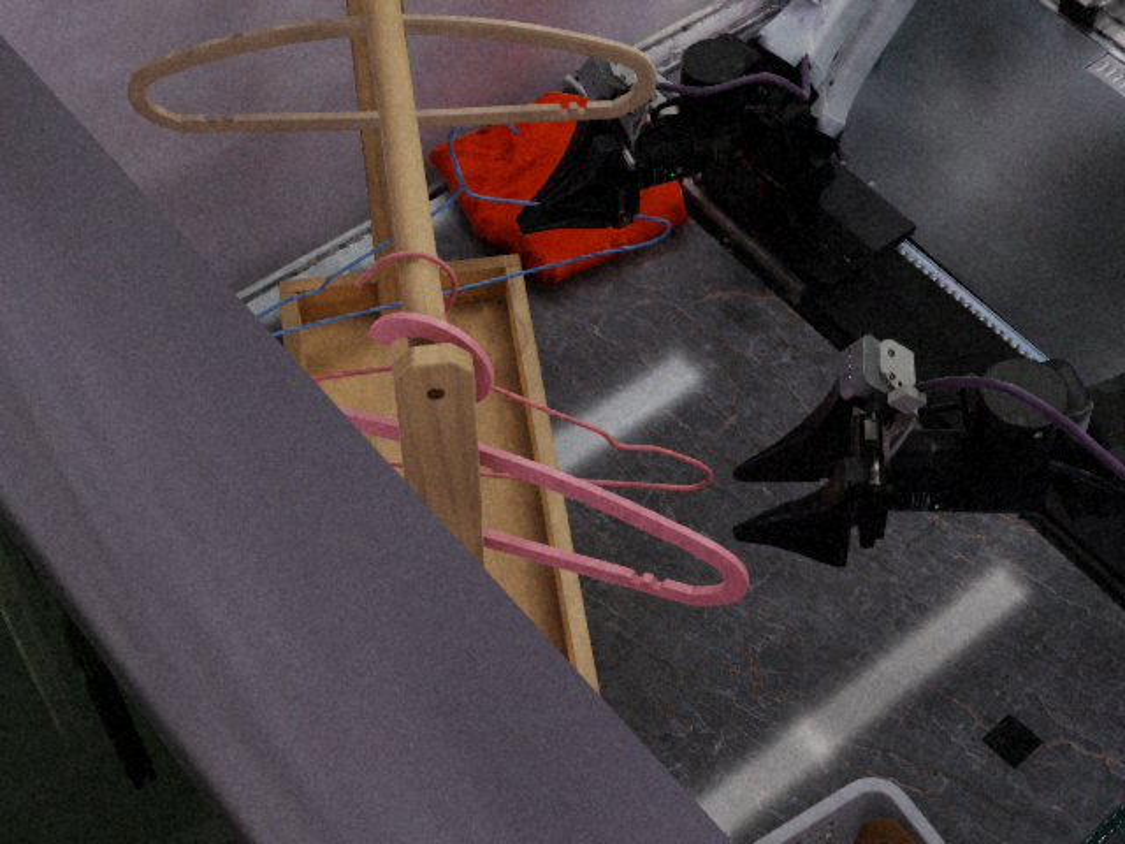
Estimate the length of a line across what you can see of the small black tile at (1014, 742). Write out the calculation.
Actual size ≈ 3.6 cm
Opposite edges: (996, 725), (1028, 756)
Apparent size = √((1028 − 996)² + (756 − 725)²) = 45 px
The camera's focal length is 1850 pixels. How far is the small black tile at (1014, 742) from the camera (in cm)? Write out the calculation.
Depth = focal length × actual size / apparent size = 1850 × 3.6 / 45 = 148.0 cm
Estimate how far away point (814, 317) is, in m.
1.848
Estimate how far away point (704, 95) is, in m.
1.587
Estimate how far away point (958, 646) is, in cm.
161.6
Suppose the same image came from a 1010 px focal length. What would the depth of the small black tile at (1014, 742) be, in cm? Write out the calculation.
Depth = focal length × actual size / apparent size = 1010 × 3.6 / 45 = 80.8 cm
